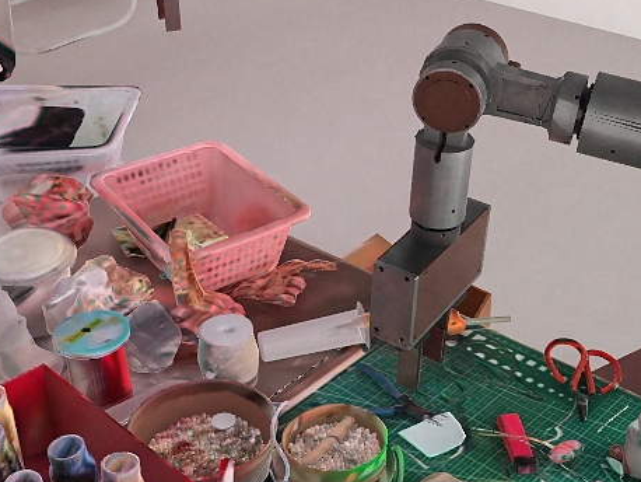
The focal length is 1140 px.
In terms of depth, which comes first from the camera: the blue handled pliers located at (423,412) or the spot at pixel (454,220)?
The spot at pixel (454,220)
Which sits further from the lens, the spot at pixel (238,405) or the spot at pixel (521,118)?
The spot at pixel (238,405)
Please tell me the depth of the spot at pixel (70,325) as seen from the camera.
~1182 millimetres
Assess if the spot at pixel (142,310) is at a larger distance from the camera than the spot at pixel (261,456). True or false?
True
i need the depth for the spot at pixel (347,447)
~1129 millimetres
